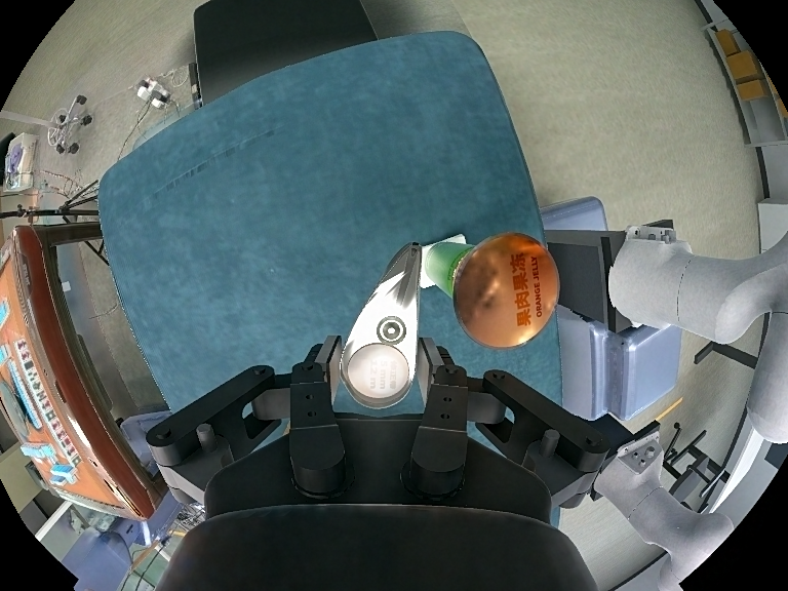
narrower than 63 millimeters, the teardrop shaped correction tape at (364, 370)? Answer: Yes
